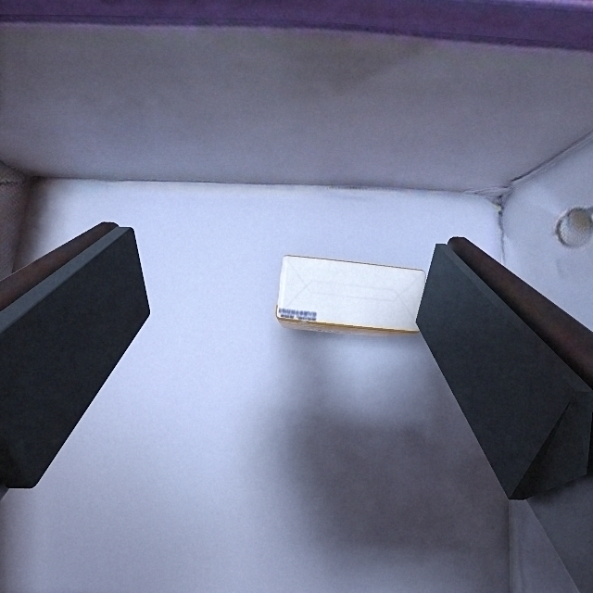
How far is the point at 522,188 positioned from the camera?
0.186 meters

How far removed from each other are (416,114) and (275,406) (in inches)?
5.98

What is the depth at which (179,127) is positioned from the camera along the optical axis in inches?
6.06

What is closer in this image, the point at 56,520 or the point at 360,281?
the point at 360,281

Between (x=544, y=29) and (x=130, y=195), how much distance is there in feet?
0.641

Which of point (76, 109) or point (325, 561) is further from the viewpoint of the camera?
point (325, 561)

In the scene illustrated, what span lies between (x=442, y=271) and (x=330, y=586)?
18.4 centimetres

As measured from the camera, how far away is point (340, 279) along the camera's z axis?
0.392 ft

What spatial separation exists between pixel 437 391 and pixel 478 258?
5.75 inches

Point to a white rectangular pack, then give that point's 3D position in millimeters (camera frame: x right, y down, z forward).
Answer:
(320,304), at (8, 3, 118)

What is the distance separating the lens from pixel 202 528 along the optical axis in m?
0.176

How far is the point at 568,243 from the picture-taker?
0.158 m

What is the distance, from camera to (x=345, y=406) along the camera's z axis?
0.612 feet

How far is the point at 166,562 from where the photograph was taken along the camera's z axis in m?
0.174

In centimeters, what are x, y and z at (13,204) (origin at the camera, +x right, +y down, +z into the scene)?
(-15.5, -5.1, 19.0)

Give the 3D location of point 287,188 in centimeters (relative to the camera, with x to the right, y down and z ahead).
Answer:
(-0.5, -6.3, 20.2)

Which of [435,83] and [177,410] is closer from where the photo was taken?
[435,83]

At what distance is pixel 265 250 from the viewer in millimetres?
197
